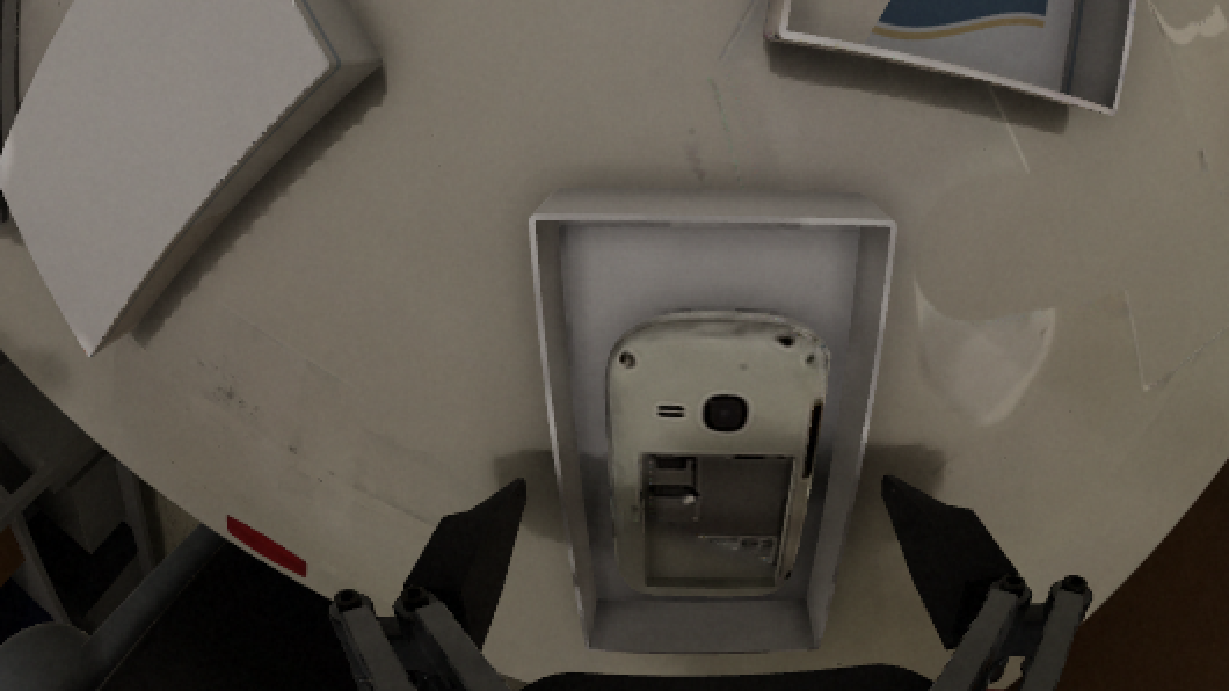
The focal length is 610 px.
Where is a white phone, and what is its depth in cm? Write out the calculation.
Pixel: (699, 522)
Opposite edges: (608, 453), (816, 453)
Size in the image = 816 − 608 = 208 px
Real size ≈ 5.7 cm
Distance = focal length × real size ÷ size in the image = 610 × 5.7 ÷ 208 = 16.7 cm
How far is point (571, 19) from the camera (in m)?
0.143
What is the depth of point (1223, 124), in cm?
14.7
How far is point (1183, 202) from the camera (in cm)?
15.7
